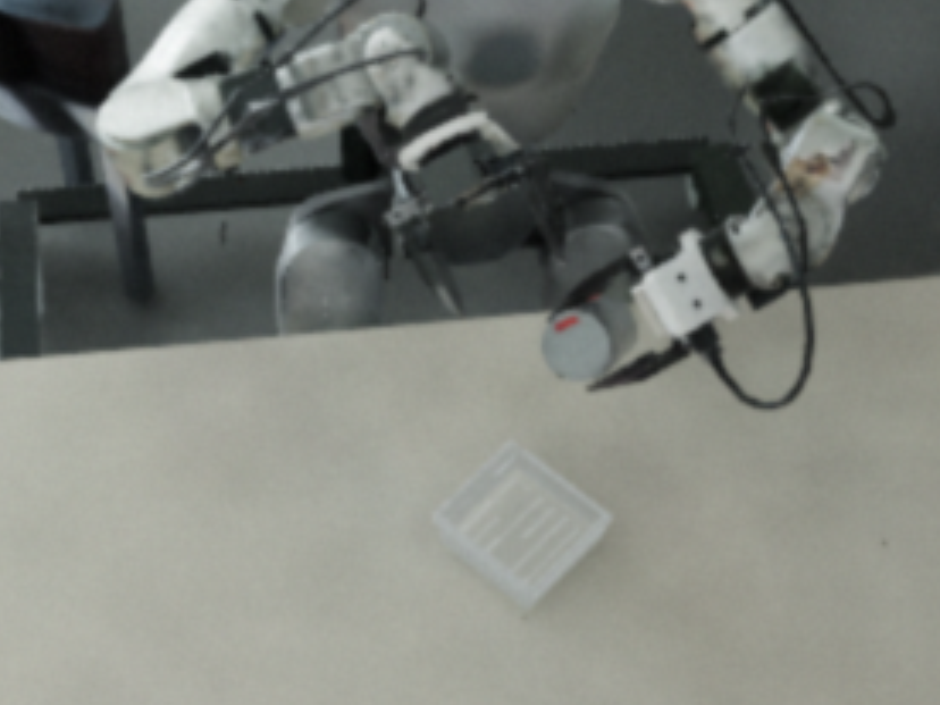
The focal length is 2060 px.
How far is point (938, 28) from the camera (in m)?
2.828
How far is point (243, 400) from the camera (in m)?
1.661
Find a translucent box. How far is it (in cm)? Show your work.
Location: (522, 505)
Edges: (466, 480), (571, 564)
Size in pixels = √((571 − 466)² + (564 − 480)²) = 134 px
Physical size ≈ 10.1 cm
Depth = focal length × physical size ÷ size in pixels = 2060 × 10.1 ÷ 134 = 155.3 cm
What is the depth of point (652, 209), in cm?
269.8
